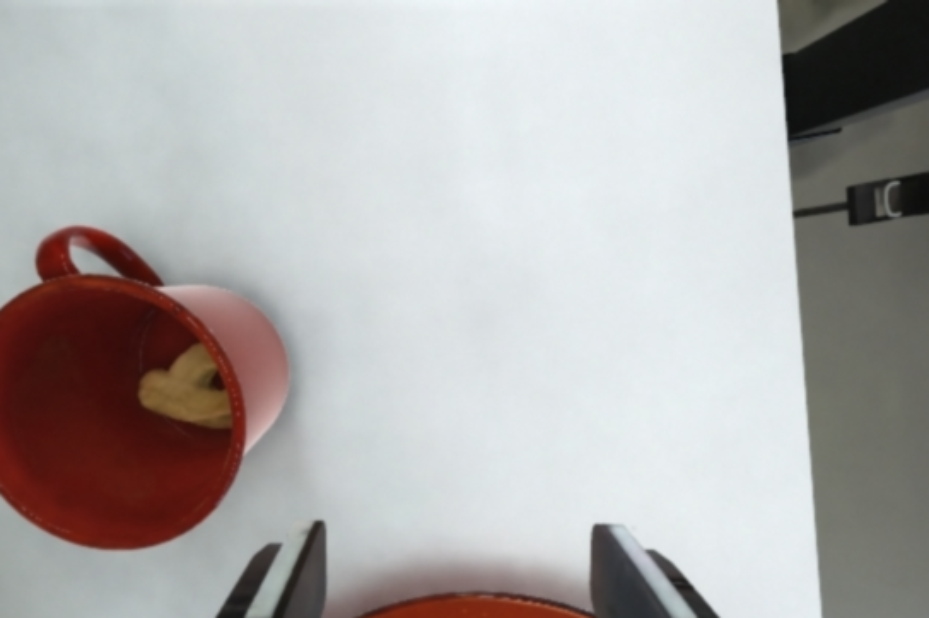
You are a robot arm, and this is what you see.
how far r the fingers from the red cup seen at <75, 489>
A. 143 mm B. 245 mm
A
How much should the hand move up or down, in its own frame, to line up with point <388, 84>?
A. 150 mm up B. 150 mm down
A
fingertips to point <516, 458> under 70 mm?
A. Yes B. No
B
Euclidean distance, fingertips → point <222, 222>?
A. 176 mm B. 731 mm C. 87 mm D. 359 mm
A
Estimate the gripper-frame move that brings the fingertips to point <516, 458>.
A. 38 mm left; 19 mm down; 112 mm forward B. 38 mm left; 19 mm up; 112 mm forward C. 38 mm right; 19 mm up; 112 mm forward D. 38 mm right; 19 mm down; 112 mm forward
D
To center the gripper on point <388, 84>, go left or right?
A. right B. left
B
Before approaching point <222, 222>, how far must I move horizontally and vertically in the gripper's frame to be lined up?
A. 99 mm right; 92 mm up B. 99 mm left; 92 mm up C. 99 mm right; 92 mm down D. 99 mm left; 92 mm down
B
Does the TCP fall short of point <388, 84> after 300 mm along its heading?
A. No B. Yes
A
